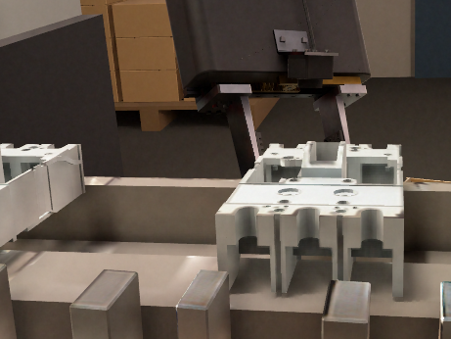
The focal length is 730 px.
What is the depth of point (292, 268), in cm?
31.4
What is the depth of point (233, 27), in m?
0.502
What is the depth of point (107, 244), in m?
0.436
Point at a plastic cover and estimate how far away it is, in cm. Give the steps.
Location: (324, 209)
Opposite edges: (215, 214), (403, 219)
Apparent size = √((403 − 215)² + (219 − 214)²) = 188 px
Real size ≈ 7.5 cm
Depth = focal length × real size ÷ apparent size = 730 × 7.5 ÷ 188 = 29.1 cm
